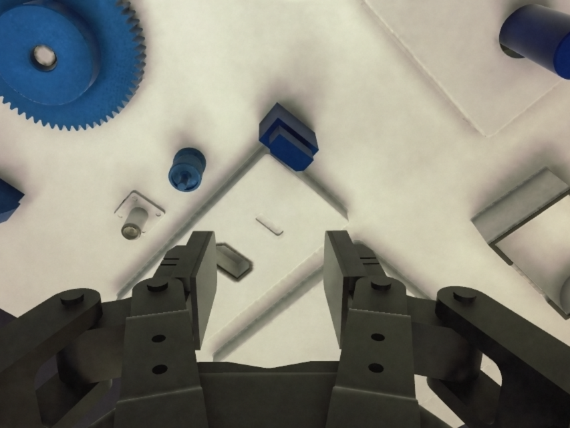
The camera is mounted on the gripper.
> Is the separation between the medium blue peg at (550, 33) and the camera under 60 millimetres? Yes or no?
No
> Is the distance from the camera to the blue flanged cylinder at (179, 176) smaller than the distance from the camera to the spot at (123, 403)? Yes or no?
No
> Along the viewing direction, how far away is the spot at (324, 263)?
159 millimetres
